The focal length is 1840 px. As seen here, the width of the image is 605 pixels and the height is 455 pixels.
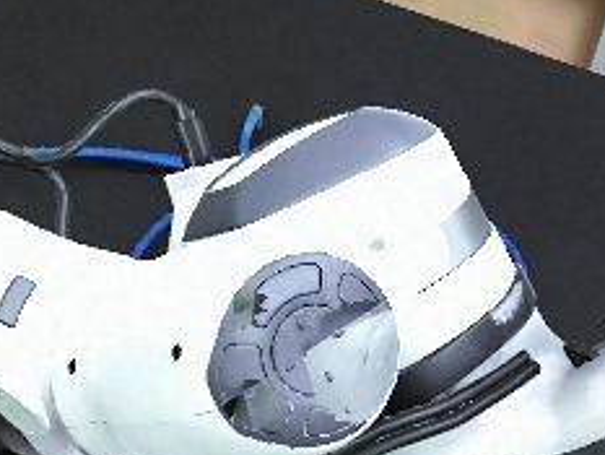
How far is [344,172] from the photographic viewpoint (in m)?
0.702

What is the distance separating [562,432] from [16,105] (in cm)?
87.2

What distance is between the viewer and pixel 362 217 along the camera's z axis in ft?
2.239

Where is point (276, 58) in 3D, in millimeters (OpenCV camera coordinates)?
(-22, -147, 1612)

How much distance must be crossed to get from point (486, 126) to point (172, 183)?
79.0cm

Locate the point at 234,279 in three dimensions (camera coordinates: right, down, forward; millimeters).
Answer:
(-23, 18, 639)

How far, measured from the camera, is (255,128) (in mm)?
1524

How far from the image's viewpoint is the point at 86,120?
149.2 centimetres

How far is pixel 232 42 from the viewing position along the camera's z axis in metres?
1.620

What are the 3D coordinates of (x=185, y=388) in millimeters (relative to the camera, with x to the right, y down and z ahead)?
(-40, 56, 642)

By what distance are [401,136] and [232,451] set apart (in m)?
0.147

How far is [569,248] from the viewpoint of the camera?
1466 mm

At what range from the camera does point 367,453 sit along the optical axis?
688 mm

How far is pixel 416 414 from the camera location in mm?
690

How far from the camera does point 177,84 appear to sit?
1555mm
